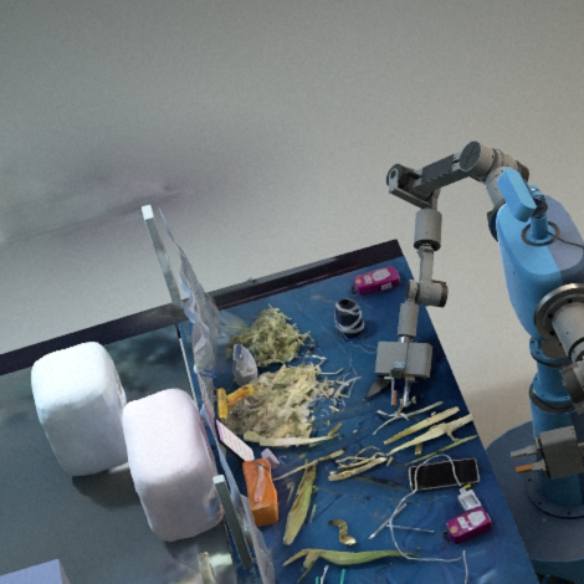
line length the magenta rounded box @ [372, 285] to point [308, 536] = 0.84 meters
the magenta rounded box @ [372, 285] camera distance = 4.73 meters
range point [426, 517] to the orange rounded block @ [261, 483] = 0.41 meters
point [380, 393] to the phone @ [228, 439] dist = 0.44 meters
distance from camera to the orange rounded block @ [261, 483] = 4.23 meters
sensor-to-thin translucent grey sheet @ [210, 318] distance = 4.74 meters
depth to point [524, 536] = 4.61 meters
